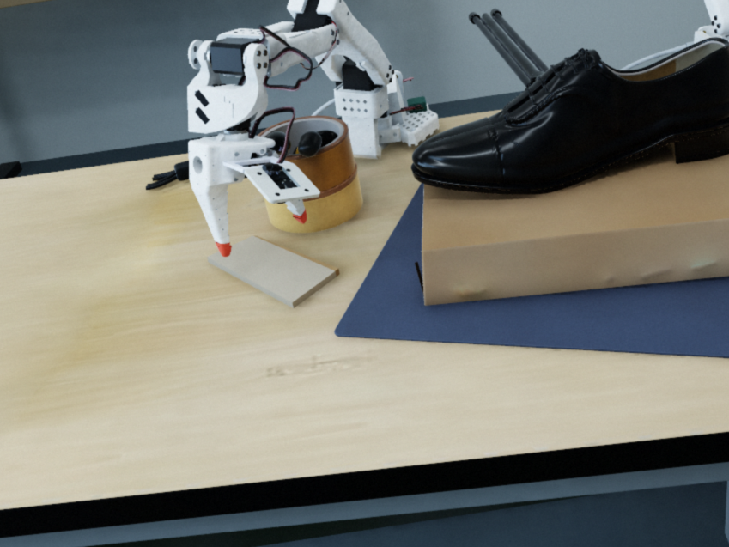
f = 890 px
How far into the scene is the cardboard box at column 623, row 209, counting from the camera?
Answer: Approximately 0.687 metres.
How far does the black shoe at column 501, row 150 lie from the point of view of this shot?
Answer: The black shoe at column 501, row 150 sits about 0.722 metres away.
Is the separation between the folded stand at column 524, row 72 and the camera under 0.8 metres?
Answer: No
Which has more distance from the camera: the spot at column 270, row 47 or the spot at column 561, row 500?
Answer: Looks like the spot at column 561, row 500.
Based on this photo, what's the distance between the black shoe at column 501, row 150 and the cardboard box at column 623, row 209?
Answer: That's roughly 0.109 metres.
